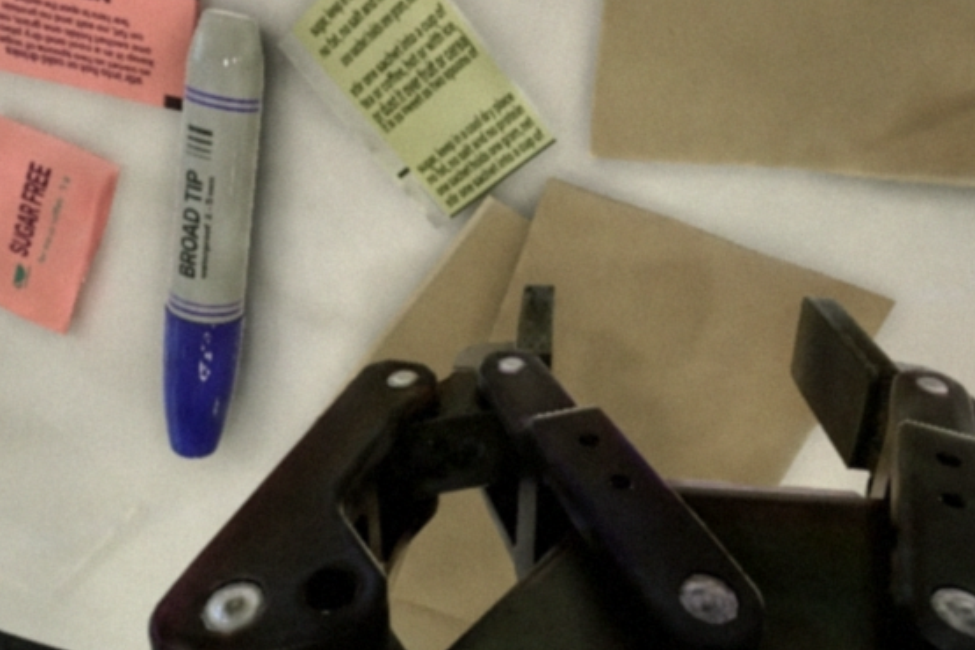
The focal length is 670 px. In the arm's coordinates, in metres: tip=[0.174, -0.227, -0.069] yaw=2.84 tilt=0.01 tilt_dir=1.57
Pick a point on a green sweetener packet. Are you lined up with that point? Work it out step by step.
Green sweetener packet: pixel (429, 123)
Going straight down, the gripper lands at: (654, 273)
Error right in the picture ≈ -0.066 m
Error up in the picture ≈ 0.040 m
Picture right, in the arm's axes = (cos(yaw), sin(yaw)) = (cos(2.84), sin(2.84)) = (-0.955, 0.297)
Picture up, in the arm's axes = (-sin(yaw), cos(yaw)) = (-0.297, -0.955)
Move = error right × picture right + error up × picture up = -0.066 × (-0.955, 0.297) + 0.040 × (-0.297, -0.955) = (0.051, -0.058) m
Goal = tip + move = (0.174, -0.227) + (0.051, -0.058) = (0.225, -0.285) m
Length of the move = √(0.051² + (-0.058)²) = 0.077 m
Lined up (within 0.02 m)? 0.077 ≥ 0.02, so no
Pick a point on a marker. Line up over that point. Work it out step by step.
Marker: pixel (199, 273)
Going straight down, the gripper lands at: (654, 273)
Error right in the picture ≈ -0.128 m
Error up in the picture ≈ -0.001 m
Picture right, in the arm's axes = (cos(yaw), sin(yaw)) = (cos(2.84), sin(2.84)) = (-0.955, 0.297)
Picture up, in the arm's axes = (-sin(yaw), cos(yaw)) = (-0.297, -0.955)
Move = error right × picture right + error up × picture up = -0.128 × (-0.955, 0.297) + (-0.001) × (-0.297, -0.955) = (0.123, -0.037) m
Goal = tip + move = (0.174, -0.227) + (0.123, -0.037) = (0.297, -0.264) m
Length of the move = √(0.123² + (-0.037)²) = 0.128 m
Lined up already (within 0.02 m)? 0.128 ≥ 0.02, so no
